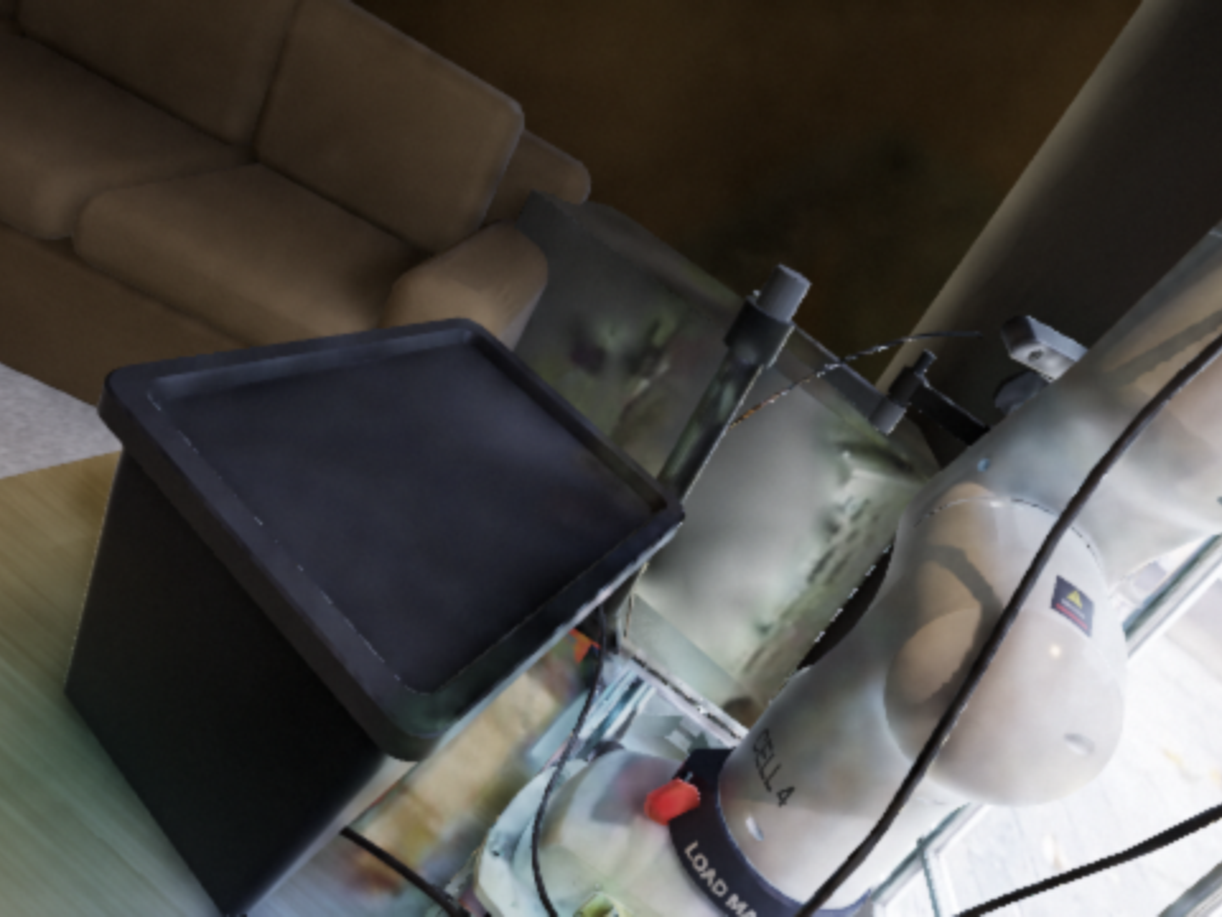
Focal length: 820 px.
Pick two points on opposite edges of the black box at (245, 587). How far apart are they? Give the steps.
Actual size ≈ 41.8 cm
Edges: (90, 730), (507, 349)
Size in pixels = √((507 - 90)² + (730 - 349)²) = 565 px
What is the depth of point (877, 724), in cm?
37.3
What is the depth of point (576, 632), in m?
0.844
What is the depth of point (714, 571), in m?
2.123
